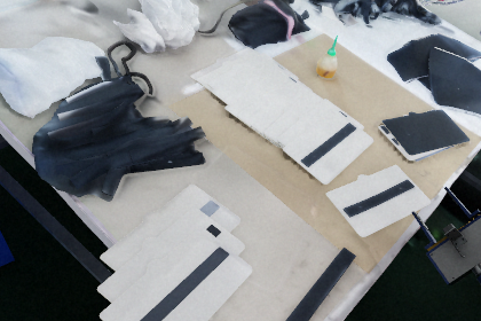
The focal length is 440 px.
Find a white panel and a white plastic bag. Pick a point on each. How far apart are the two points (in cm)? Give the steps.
White panel: pixel (333, 156), depth: about 127.0 cm
White plastic bag: pixel (44, 75), depth: about 111.5 cm
Offset across the image: about 77.2 cm
Depth offset = 127.0 - 111.5 = 15.5 cm
Straight-line distance = sqrt(offset across the image^2 + depth offset^2) = sqrt(77.2^2 + 15.5^2) = 78.7 cm
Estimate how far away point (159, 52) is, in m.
1.39
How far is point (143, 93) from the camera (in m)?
1.25
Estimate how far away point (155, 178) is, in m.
1.07
